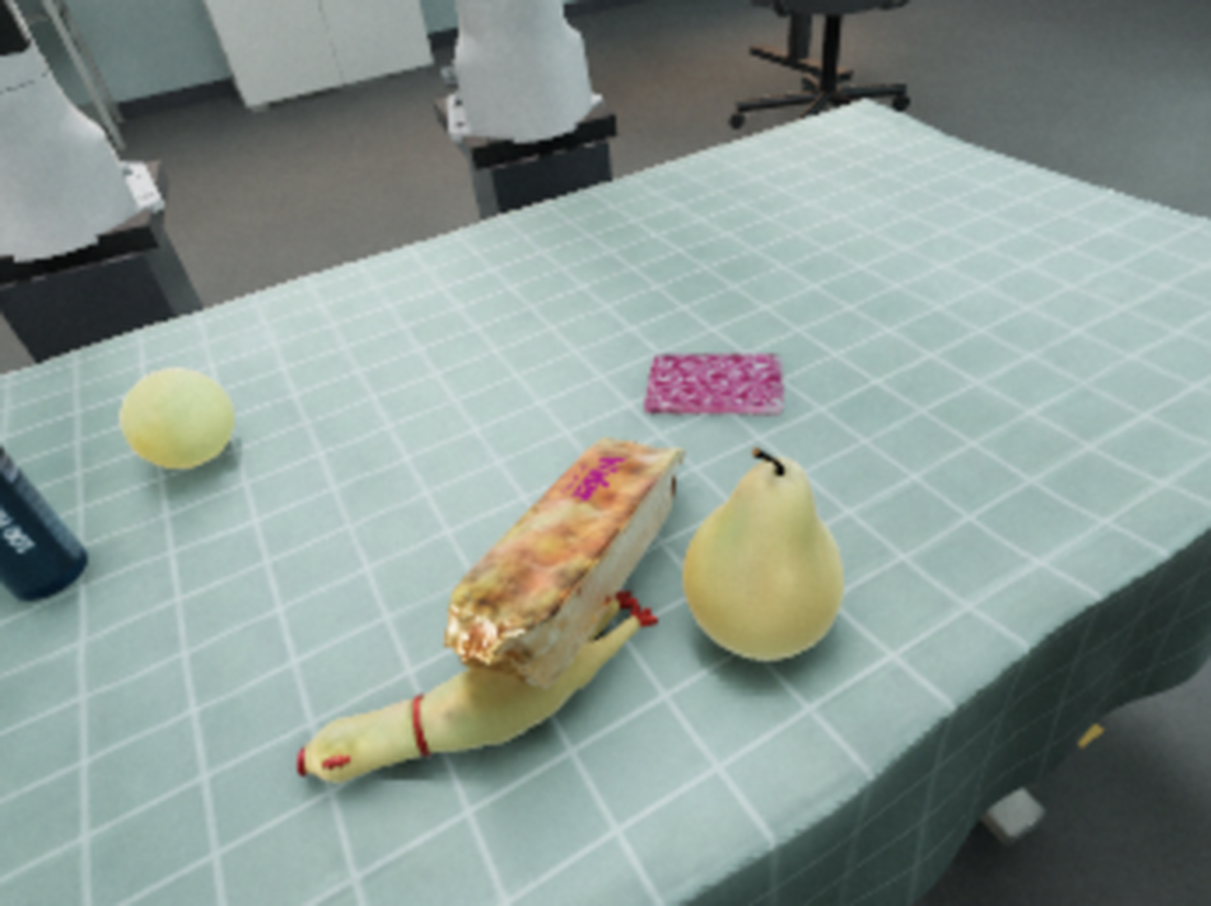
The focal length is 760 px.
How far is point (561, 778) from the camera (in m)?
0.313
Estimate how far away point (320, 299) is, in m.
0.648
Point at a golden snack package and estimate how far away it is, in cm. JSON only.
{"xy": [579, 519], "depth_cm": 34.3}
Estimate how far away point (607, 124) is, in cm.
87.0
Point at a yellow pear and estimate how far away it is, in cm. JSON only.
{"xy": [743, 561], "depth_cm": 31.6}
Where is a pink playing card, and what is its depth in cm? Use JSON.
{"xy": [757, 376], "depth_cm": 49.7}
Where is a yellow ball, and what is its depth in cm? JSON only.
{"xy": [197, 421], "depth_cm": 46.0}
